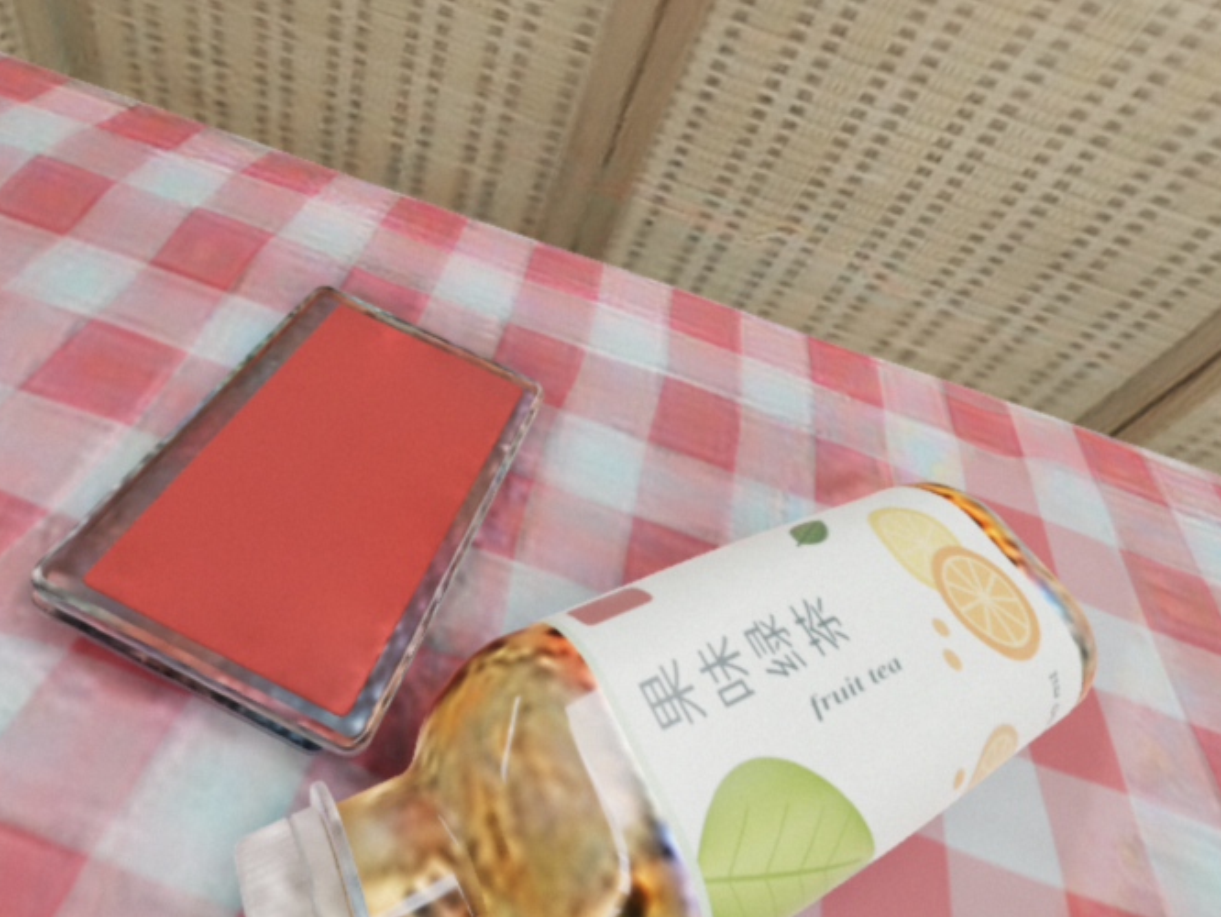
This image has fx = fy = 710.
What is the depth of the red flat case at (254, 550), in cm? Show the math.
True size ≈ 12.2 cm
Edges: (184, 689), (378, 308)
Size in the image = √((378 - 184)² + (689 - 308)²) = 428 px
Depth = focal length × true size / size in the image = 710 × 12.2 / 428 = 20.2 cm
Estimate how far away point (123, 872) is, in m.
0.14
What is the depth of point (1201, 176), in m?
0.47
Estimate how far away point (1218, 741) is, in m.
0.22
